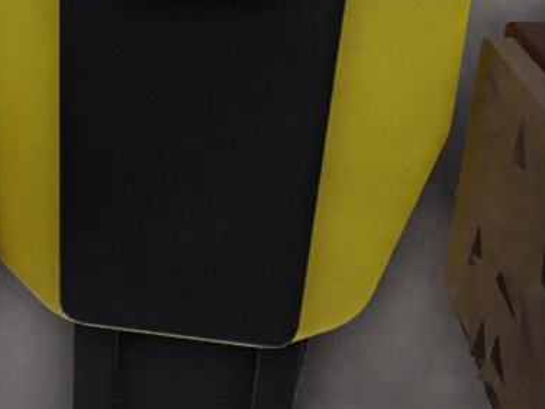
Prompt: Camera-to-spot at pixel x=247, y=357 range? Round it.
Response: approximately 3 inches

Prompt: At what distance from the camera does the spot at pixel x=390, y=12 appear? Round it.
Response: approximately 2 inches

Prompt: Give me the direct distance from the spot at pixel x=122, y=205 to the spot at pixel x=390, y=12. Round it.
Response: approximately 1 inch

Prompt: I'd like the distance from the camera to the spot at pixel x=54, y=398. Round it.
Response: approximately 4 inches

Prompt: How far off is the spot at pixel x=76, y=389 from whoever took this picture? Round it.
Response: approximately 3 inches

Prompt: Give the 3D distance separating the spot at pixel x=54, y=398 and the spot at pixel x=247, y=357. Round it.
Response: approximately 1 inch

